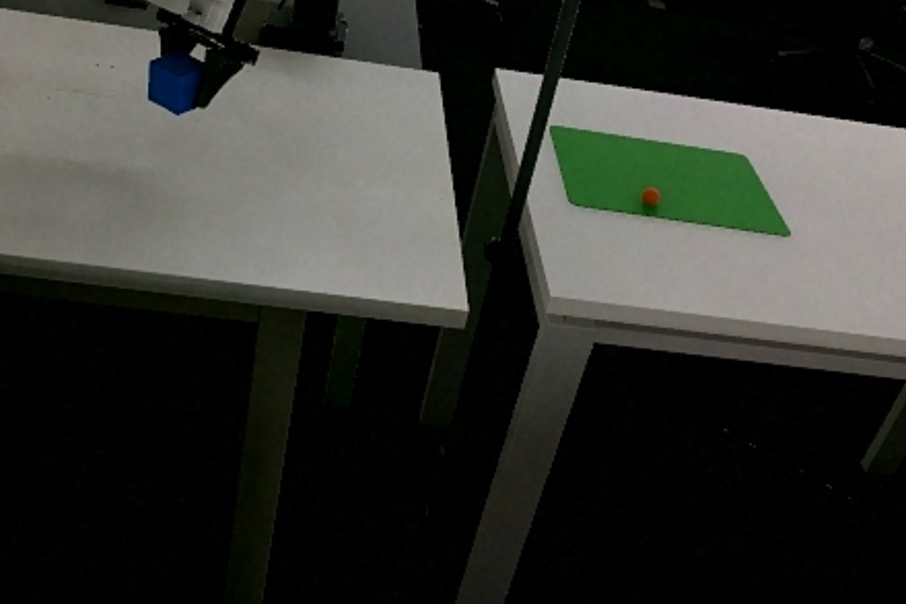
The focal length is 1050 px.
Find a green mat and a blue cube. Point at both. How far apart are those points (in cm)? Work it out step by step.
Green mat: pixel (699, 188), depth ≈ 143.5 cm
Blue cube: pixel (173, 83), depth ≈ 120.6 cm
Difference across the image ≈ 67.7 cm
Depth difference = 143.5 - 120.6 = 22.9 cm
Total distance = sqrt(difference across the image^2 + depth difference^2) = sqrt(67.7^2 + 22.9^2) = 71.5 cm
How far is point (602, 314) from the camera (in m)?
1.180
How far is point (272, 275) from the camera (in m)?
1.118
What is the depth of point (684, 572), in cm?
175.4
